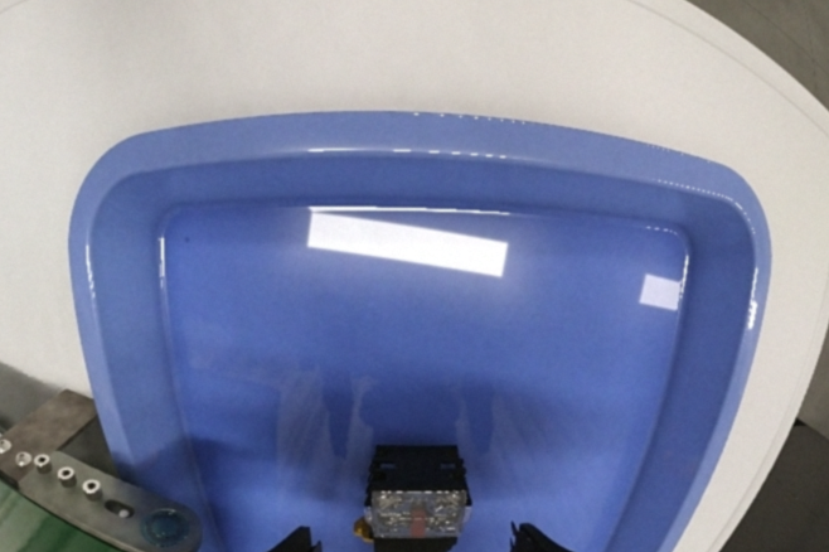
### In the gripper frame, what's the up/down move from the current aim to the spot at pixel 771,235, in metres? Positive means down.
-0.121

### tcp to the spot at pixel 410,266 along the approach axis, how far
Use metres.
0.007

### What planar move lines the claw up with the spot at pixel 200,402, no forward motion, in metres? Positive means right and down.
[-0.087, -0.047]

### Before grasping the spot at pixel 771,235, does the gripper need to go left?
No

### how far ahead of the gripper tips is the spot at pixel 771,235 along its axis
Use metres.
0.005

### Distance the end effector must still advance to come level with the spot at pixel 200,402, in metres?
0.021

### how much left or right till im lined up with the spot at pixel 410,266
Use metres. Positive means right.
-0.002

